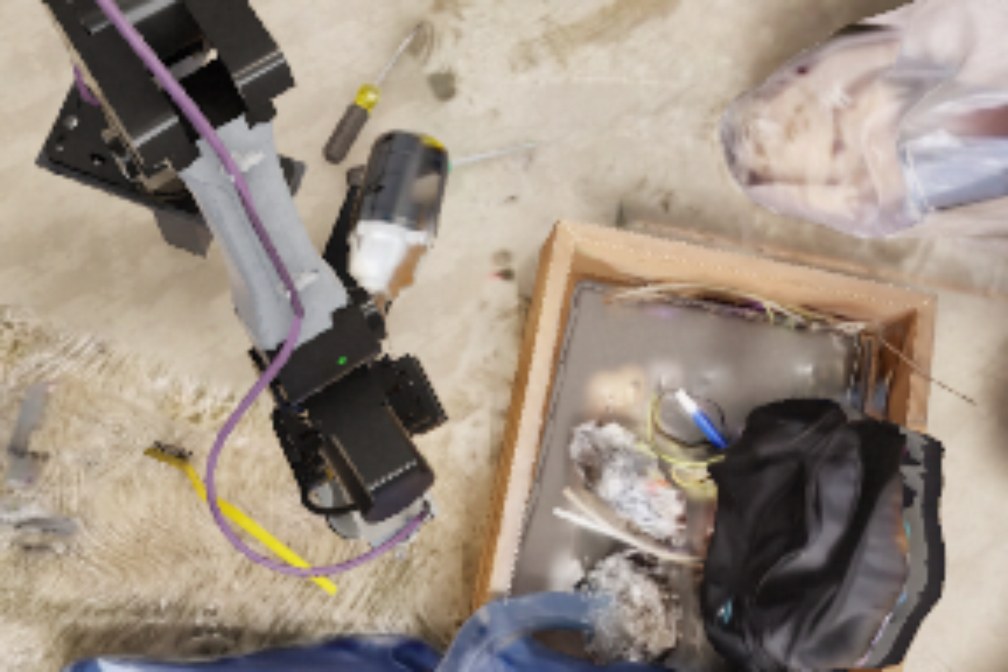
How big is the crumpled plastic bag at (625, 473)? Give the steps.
Real span ≈ 12.4 cm
Endpoints: (574, 431), (685, 523)
Apparent span = √((685 − 574)² + (523 − 431)²) = 144 px
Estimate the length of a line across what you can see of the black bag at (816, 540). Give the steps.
Real span ≈ 18.7 cm
Endpoints: (710, 540), (944, 540)
Apparent span = 944 − 710 = 234 px
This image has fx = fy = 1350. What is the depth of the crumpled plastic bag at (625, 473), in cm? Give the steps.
Depth = focal length × real span ÷ apparent span = 1350 × 12.4 ÷ 144 = 116.2 cm
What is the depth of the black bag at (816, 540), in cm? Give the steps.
Depth = focal length × real span ÷ apparent span = 1350 × 18.7 ÷ 234 = 107.9 cm
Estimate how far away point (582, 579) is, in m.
1.17
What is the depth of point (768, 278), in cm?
120.5
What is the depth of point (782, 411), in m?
1.19
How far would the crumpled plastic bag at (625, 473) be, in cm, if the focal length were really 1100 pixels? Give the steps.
Depth = focal length × real span ÷ apparent span = 1100 × 12.4 ÷ 144 = 94.7 cm
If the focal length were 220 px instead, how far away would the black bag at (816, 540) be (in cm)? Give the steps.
Depth = focal length × real span ÷ apparent span = 220 × 18.7 ÷ 234 = 17.6 cm
